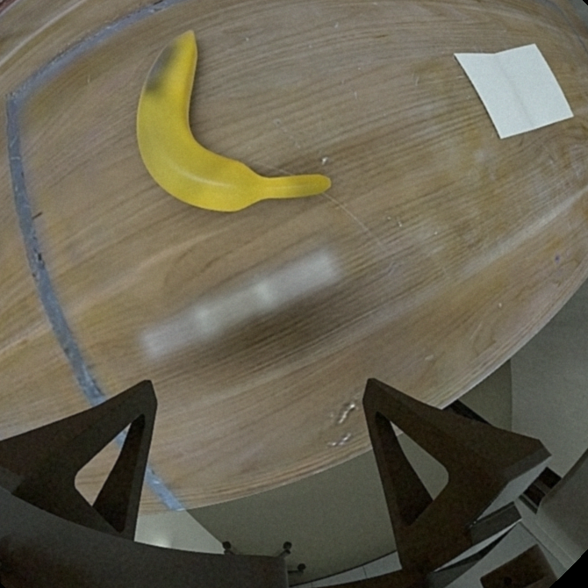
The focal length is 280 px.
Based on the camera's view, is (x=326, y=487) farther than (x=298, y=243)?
Yes

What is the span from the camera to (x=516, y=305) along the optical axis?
0.23m

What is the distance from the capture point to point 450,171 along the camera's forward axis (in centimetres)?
20.0

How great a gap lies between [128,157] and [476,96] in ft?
1.06

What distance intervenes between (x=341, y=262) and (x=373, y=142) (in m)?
0.10

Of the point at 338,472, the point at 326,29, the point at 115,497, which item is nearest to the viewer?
the point at 115,497

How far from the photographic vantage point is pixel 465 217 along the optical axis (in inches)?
8.13

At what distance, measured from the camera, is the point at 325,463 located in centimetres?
22.2

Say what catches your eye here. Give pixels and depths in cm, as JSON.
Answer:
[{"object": "folded white paper", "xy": [518, 94], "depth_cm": 19.6}]

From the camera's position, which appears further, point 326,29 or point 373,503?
point 373,503

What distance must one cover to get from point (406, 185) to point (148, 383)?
8.33 inches

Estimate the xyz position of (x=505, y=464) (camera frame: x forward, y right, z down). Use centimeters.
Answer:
(4.1, 4.5, 3.7)

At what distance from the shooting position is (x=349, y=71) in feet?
0.59

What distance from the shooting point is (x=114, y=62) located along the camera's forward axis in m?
0.15

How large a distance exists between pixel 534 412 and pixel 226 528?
1878 mm

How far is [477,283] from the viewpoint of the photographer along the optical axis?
0.22 metres

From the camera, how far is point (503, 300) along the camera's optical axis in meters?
0.22

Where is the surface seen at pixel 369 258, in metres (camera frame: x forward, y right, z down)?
(0.201, 0.055, -0.025)
